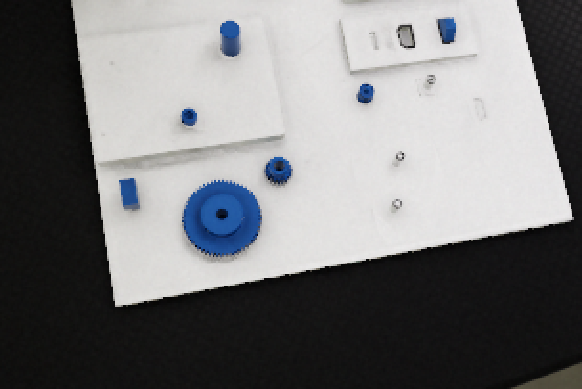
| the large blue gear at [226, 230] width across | 6.0 centimeters. |
